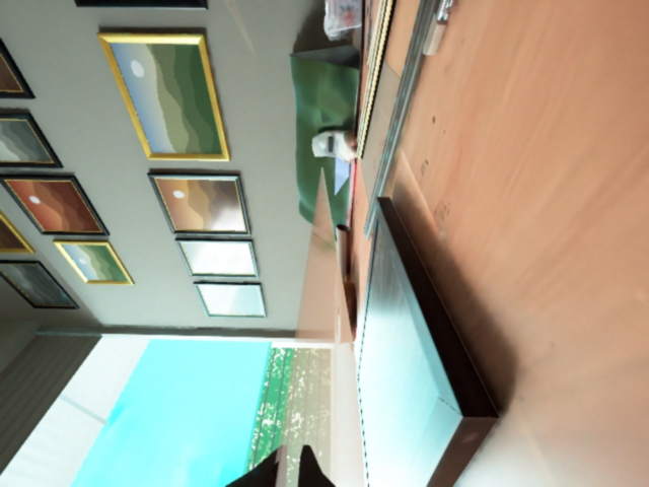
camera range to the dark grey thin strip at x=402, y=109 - 26.8 cm
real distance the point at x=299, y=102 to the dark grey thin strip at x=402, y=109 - 82.3 cm
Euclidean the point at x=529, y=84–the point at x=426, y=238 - 12.4 cm
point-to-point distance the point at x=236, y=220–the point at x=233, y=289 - 57.1 cm
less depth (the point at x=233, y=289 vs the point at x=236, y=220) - the point at x=236, y=220
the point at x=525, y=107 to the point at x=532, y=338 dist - 9.2 cm
